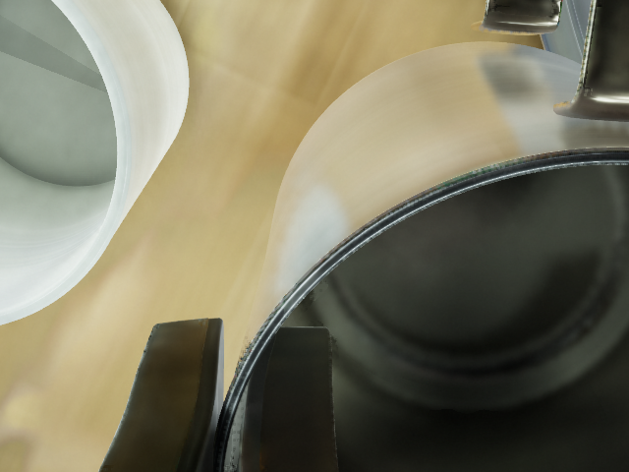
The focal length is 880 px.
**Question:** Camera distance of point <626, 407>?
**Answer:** 6 inches.

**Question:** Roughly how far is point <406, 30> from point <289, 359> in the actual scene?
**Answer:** 6 inches.

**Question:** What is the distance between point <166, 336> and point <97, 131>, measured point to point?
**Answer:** 6 inches.

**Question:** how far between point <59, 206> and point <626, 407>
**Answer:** 6 inches.

